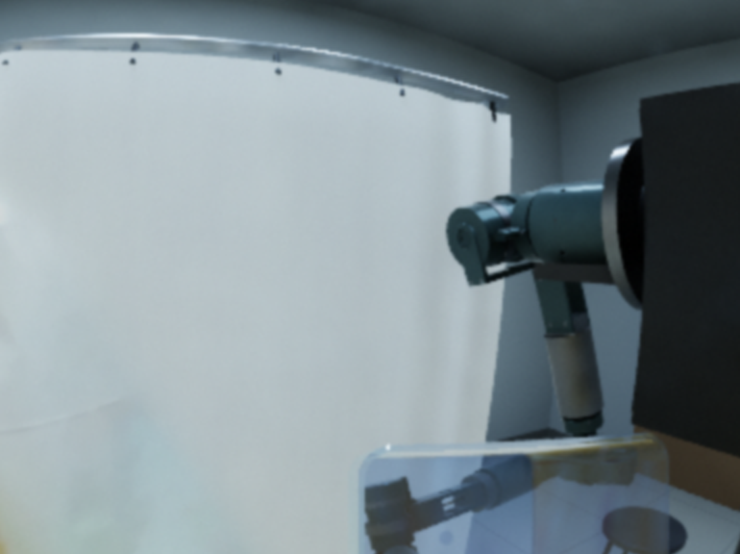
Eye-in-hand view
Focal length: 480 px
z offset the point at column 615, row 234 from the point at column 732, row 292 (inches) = 4
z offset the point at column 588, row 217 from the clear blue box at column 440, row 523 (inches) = 8
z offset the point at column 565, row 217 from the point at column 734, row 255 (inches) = 7
